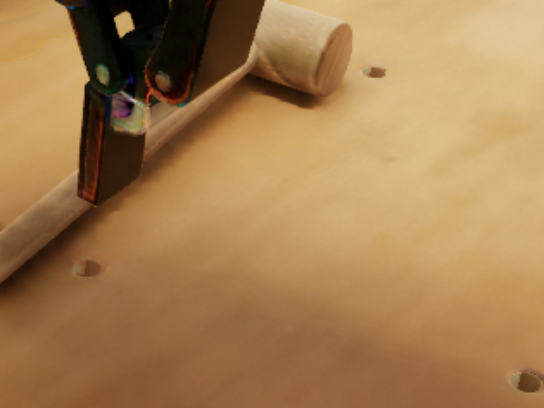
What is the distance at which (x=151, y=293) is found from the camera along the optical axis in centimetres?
41.0

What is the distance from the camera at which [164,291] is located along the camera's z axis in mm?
411

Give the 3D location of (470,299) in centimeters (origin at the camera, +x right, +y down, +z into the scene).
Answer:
(5.8, 2.8, 41.7)

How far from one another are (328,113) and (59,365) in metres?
0.163

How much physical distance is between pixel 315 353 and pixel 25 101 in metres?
0.164

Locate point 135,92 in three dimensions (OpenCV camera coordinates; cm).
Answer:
(-3.4, -2.8, 35.4)

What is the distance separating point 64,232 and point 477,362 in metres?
0.132

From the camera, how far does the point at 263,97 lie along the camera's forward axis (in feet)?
1.669

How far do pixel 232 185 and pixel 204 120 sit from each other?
0.042 m

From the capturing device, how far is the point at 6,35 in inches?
21.13

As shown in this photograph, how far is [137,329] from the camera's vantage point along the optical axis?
396 mm

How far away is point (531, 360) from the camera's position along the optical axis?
39.6 cm

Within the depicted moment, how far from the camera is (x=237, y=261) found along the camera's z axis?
1.396 feet

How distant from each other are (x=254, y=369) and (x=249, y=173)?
0.098 meters

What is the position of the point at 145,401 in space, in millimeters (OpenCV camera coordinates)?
(-33, 53, 371)

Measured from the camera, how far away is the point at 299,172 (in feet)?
1.539

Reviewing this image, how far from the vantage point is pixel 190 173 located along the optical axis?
0.464 metres

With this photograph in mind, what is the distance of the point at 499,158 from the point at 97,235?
143 mm
